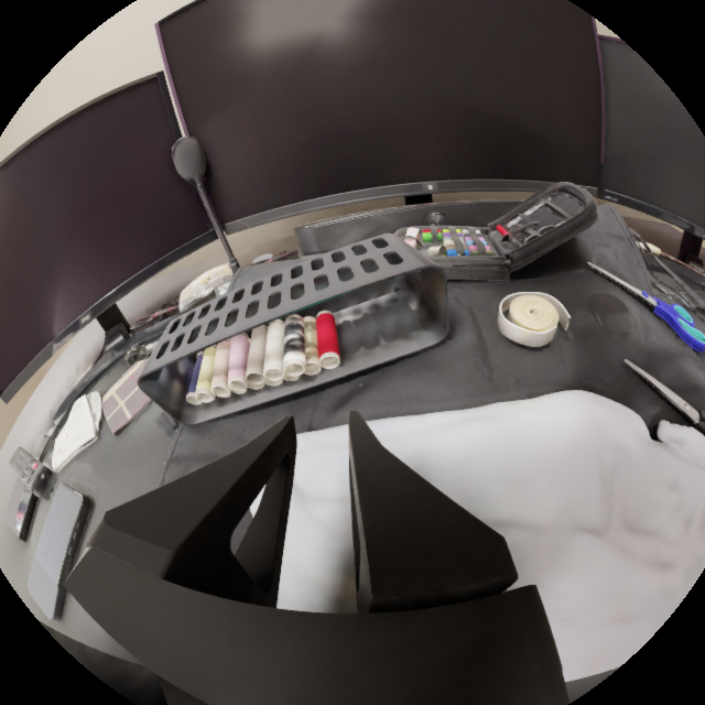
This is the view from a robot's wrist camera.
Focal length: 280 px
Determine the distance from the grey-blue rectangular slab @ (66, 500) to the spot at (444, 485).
The grey-blue rectangular slab @ (66, 500) and the spot at (444, 485) are 384 mm apart.

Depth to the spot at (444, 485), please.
The camera is separated from the spot at (444, 485) by 136 mm.

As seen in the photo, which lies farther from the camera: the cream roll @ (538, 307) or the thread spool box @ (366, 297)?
Measured from the camera, the farther of the cream roll @ (538, 307) and the thread spool box @ (366, 297) is the thread spool box.

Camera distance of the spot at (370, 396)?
From the viewpoint of this photo, the spot at (370, 396) is 224 mm away.

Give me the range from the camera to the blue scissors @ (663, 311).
Looking through the camera, the blue scissors @ (663, 311) is about 185 mm away.

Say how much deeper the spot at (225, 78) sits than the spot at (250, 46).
Subtracting the depth of the spot at (250, 46) from that of the spot at (225, 78) gives 29 mm.

